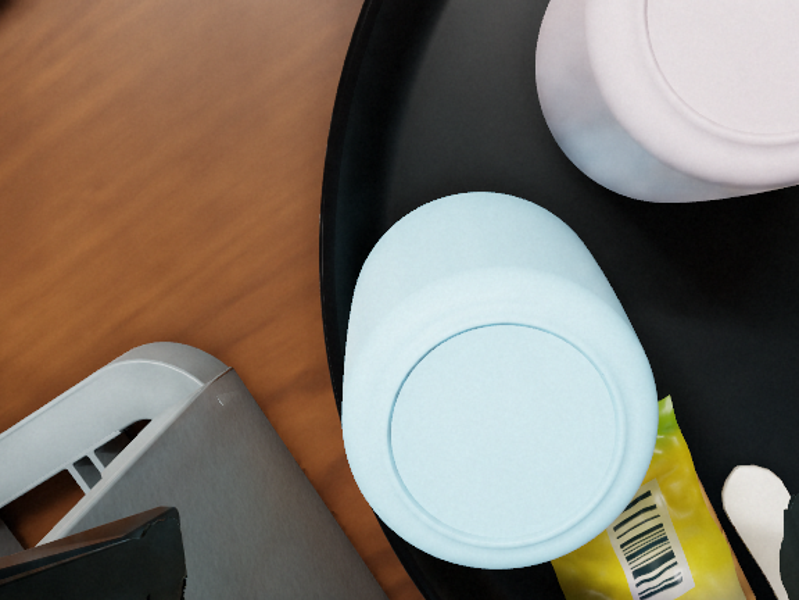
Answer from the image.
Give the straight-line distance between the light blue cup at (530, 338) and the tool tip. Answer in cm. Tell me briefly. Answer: approx 3.3cm
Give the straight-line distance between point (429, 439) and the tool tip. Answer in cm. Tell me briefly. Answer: approx 2.3cm
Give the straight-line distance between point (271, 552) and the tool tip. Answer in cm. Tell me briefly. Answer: approx 12.0cm
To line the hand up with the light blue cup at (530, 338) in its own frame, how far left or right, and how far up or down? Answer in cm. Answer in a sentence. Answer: Move the gripper 0.8cm right and 2.4cm up.
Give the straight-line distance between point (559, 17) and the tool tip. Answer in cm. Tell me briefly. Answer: approx 10.1cm
